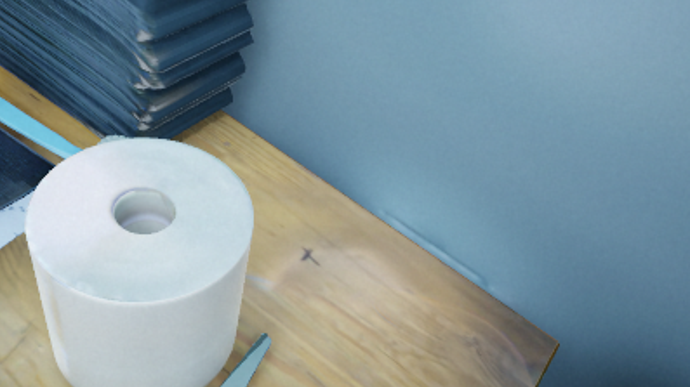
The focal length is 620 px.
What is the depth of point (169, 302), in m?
0.266
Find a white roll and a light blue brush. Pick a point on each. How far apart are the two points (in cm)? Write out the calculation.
White roll: at (103, 275), depth ≈ 26.5 cm
Light blue brush: at (33, 134), depth ≈ 44.1 cm
Gap across the image ≈ 14.1 cm
Depth gap = 44.1 − 26.5 = 17.6 cm
Distance = √(gap across the image² + depth gap²) = √(14.1² + 17.6²) = 22.6 cm
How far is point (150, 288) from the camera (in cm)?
26.6
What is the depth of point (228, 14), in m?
0.424
